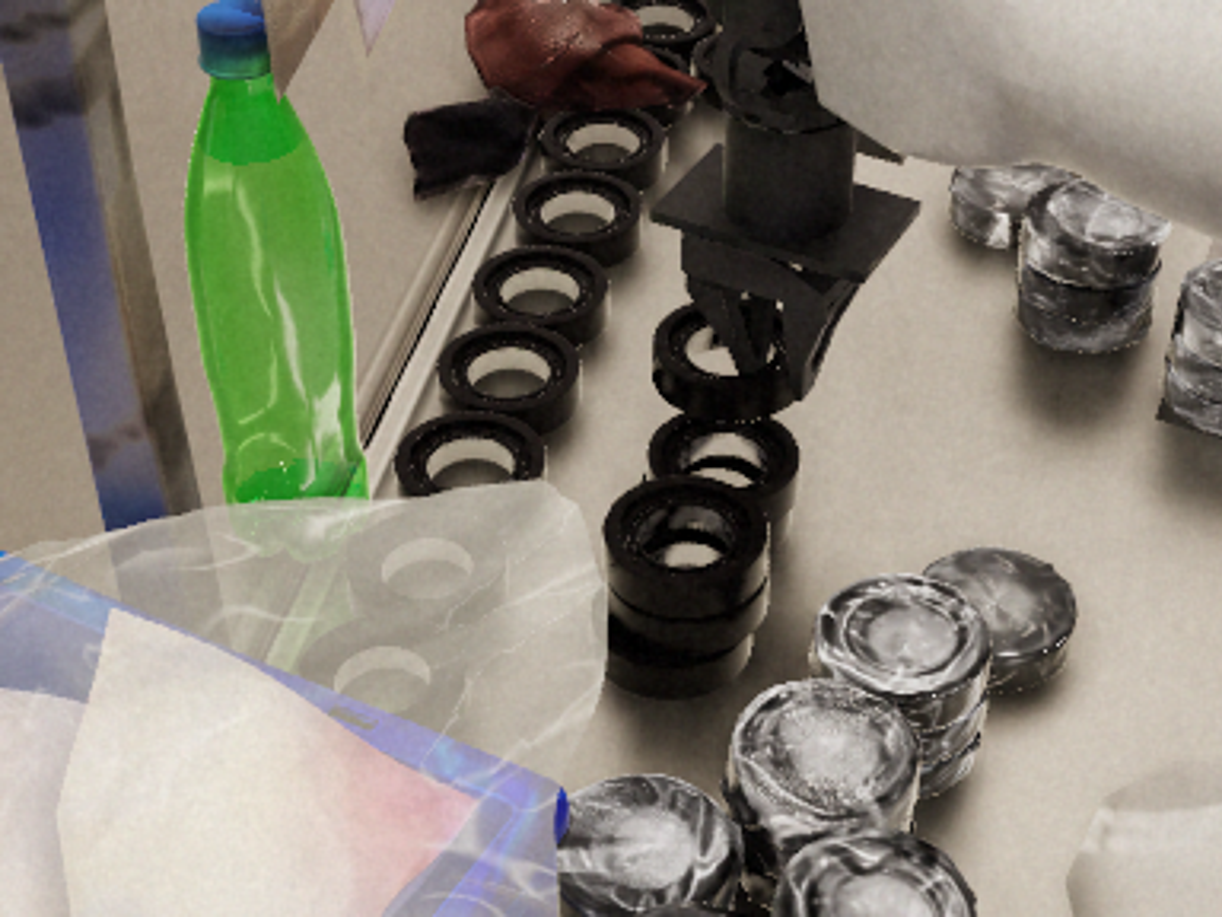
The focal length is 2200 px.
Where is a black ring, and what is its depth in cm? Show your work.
Location: (529, 211)
Endpoints: (513, 221), (642, 221)
Size in pixels = 642 - 513 = 129 px
Real size ~ 7.1 cm
Distance from the camera = focal length * real size / size in pixels = 2200 * 7.1 / 129 = 121.1 cm
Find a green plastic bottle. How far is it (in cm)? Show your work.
Location: (275, 380)
Endpoints: (191, 299), (349, 281)
Size in pixels = sqrt((349 - 191)**2 + (299 - 281)**2) = 159 px
Real size ~ 6.6 cm
Distance from the camera = focal length * real size / size in pixels = 2200 * 6.6 / 159 = 91.3 cm
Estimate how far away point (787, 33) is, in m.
0.873
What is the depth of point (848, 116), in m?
0.847
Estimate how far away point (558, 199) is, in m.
1.245
